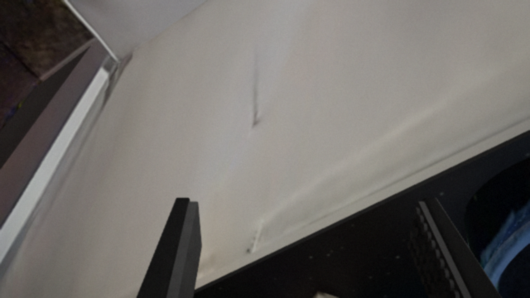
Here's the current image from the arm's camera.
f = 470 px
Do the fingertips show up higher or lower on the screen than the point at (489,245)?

Higher.

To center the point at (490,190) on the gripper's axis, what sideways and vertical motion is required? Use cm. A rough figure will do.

Right by 13 cm, down by 7 cm.

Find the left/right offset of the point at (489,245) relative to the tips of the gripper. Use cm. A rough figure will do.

Right by 12 cm.

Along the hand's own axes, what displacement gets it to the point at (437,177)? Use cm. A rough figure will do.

Right by 10 cm, down by 7 cm, forward by 12 cm.

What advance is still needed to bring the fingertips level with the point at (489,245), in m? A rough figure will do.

Approx. 0.07 m.

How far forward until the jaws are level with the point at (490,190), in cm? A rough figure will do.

Approx. 11 cm.

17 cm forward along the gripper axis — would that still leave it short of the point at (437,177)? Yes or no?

No.

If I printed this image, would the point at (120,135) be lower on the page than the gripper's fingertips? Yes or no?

No.

